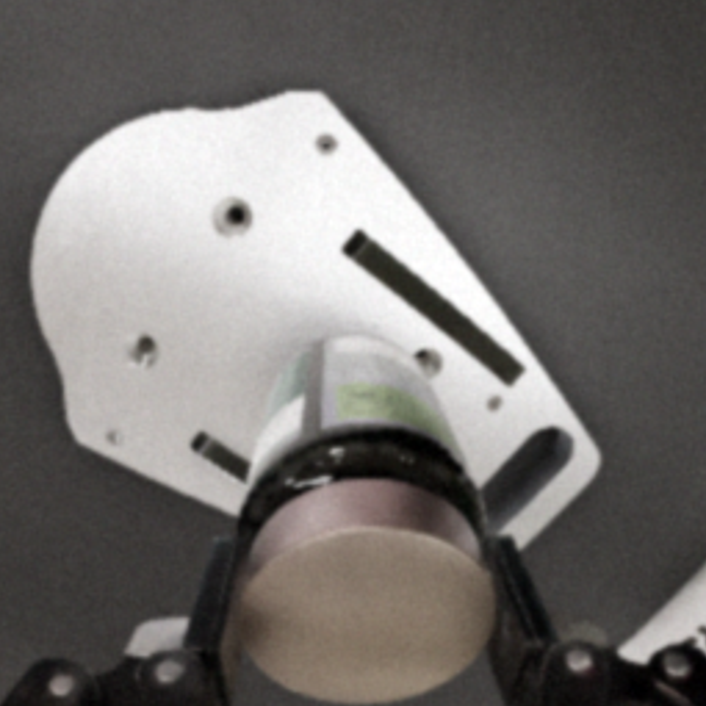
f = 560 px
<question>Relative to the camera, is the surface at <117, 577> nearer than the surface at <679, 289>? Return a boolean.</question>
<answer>false</answer>
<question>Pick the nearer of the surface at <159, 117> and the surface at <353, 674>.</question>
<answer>surface at <353, 674></answer>
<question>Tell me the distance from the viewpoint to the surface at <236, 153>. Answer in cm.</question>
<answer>20.4</answer>
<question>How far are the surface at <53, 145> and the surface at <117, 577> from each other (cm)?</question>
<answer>24.1</answer>
